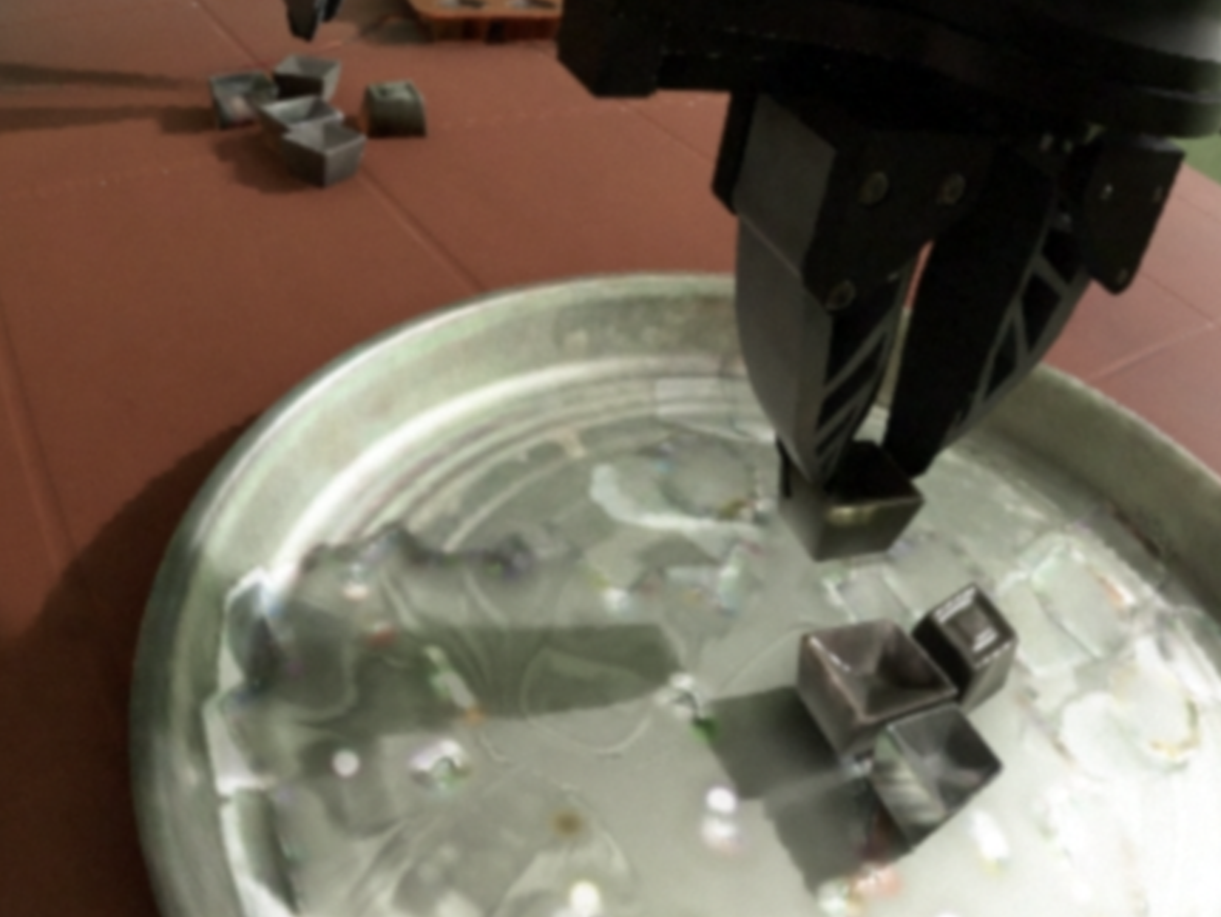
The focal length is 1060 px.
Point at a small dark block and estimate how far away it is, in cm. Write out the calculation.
Position in the image: (878, 492)
Opposite edges: (784, 519), (913, 484)
Apparent span = √((913 - 784)² + (519 - 484)²) = 134 px
True span ≈ 2.8 cm
Distance from the camera = focal length × true span / apparent span = 1060 × 2.8 / 134 = 22.1 cm
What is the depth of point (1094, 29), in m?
0.124
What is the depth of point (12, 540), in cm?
21.6
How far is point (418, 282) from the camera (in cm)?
33.3
